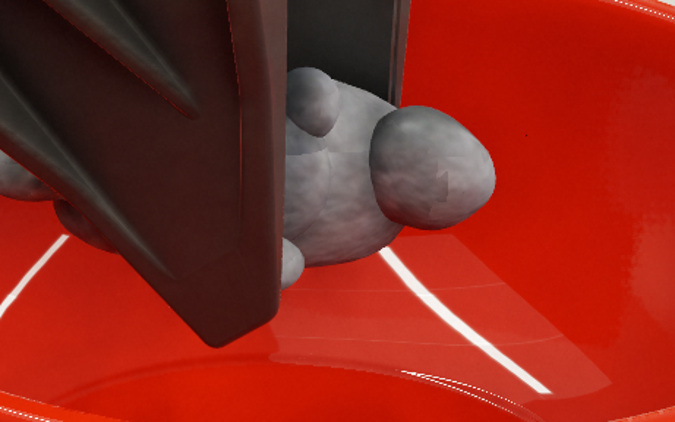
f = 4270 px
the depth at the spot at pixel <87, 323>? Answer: about 60.3 cm
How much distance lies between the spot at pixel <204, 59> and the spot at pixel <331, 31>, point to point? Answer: about 4.5 cm
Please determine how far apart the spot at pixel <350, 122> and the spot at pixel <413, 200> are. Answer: about 1.3 cm
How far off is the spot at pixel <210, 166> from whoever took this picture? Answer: about 53.9 cm
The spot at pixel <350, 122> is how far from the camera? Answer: about 56.0 cm
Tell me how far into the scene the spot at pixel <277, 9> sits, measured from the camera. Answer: about 52.3 cm
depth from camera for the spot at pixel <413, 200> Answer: about 55.8 cm
